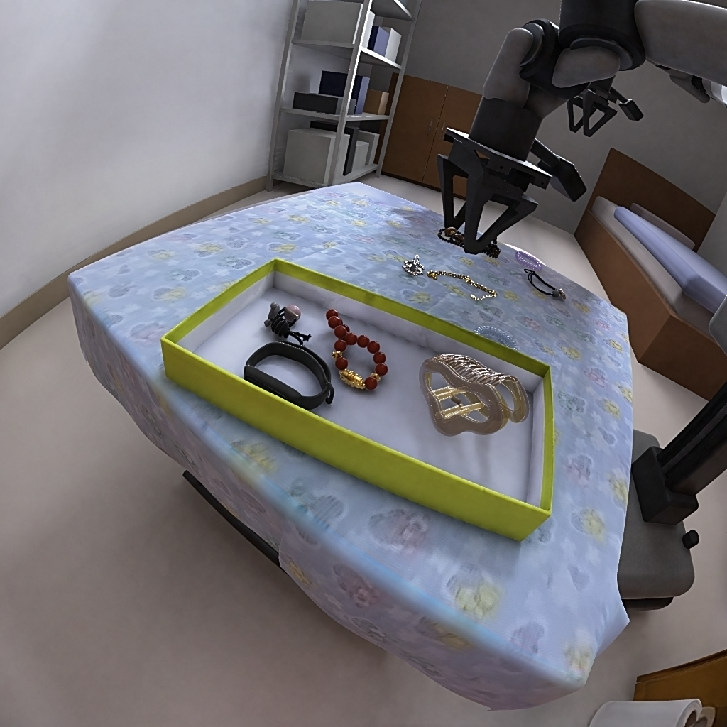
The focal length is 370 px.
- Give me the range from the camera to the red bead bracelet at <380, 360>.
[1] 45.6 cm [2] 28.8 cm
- [2]
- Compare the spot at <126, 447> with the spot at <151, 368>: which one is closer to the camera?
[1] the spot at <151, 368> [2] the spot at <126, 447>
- [1]
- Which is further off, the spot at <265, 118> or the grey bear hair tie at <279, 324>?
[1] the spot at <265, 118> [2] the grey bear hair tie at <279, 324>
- [1]
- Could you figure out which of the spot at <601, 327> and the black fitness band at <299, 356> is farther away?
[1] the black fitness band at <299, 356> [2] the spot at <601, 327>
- [2]
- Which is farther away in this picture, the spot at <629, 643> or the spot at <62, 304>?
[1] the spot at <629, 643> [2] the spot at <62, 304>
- [2]
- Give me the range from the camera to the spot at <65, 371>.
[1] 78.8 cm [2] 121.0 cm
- [1]
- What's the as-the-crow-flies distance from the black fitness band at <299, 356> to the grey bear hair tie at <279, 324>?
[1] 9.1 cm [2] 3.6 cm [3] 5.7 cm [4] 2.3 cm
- [2]
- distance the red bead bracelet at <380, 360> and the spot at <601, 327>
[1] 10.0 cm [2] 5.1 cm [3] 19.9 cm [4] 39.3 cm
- [4]
